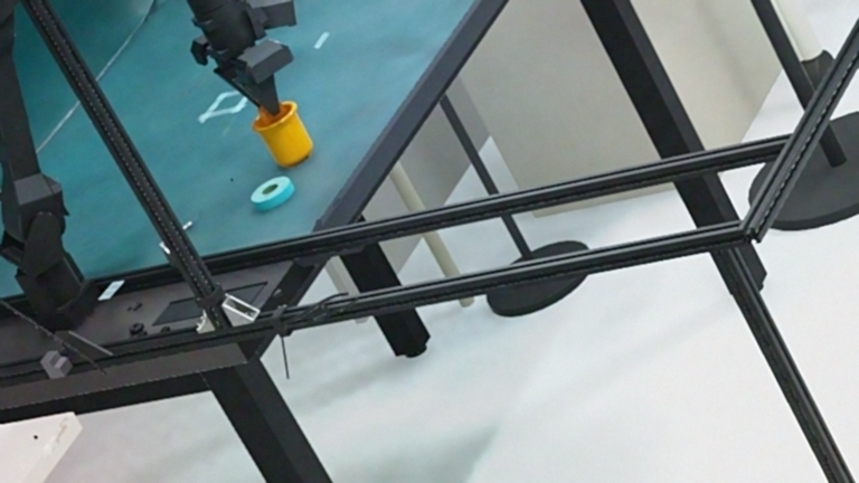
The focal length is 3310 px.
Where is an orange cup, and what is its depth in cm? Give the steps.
Pixel: (288, 140)
Edges: (267, 147), (302, 126)
Apparent size = sqrt((302 - 267)**2 + (147 - 126)**2) = 41 px
Physical size ~ 4.9 cm
Depth = focal length * physical size / apparent size = 3310 * 4.9 / 41 = 395.6 cm
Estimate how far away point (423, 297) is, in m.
3.50
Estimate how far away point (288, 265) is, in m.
3.76
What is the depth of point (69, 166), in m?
4.35
